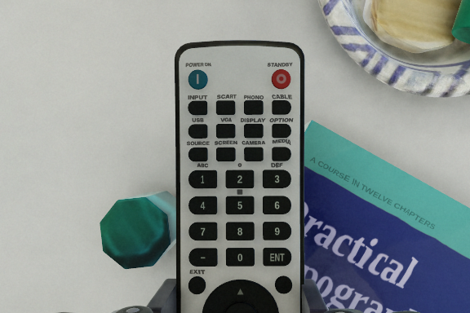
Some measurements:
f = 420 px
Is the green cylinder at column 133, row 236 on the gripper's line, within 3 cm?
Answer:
no
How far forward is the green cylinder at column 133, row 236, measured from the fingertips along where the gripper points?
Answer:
5.3 cm
